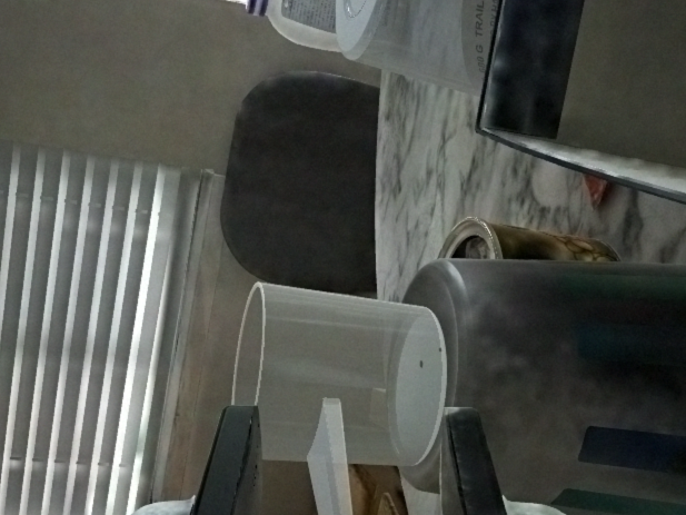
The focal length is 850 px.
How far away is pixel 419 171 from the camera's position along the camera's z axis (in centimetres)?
65.2

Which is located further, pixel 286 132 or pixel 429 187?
pixel 286 132

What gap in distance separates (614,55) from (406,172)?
44.7cm

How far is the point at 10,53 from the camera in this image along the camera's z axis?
64.09 inches

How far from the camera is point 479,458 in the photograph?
0.15m

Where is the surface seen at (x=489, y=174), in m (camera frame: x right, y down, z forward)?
(0.090, -0.051, 0.519)

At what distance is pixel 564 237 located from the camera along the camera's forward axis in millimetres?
372

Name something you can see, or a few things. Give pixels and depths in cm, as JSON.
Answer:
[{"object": "clear plastic container", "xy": [364, 382], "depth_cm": 20.8}]

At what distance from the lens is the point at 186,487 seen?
201.9cm

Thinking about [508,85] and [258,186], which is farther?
[258,186]

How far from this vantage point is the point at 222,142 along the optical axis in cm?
176.0

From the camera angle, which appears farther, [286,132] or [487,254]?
[286,132]

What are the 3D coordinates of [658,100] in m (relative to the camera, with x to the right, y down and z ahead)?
(0.092, -0.046, 0.244)

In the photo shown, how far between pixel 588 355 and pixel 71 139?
5.341 ft

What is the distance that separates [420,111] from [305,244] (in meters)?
1.07

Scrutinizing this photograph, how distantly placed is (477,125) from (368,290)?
148.9 centimetres

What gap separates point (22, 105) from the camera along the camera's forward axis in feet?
5.46

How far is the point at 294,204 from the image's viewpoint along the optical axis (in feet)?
5.59
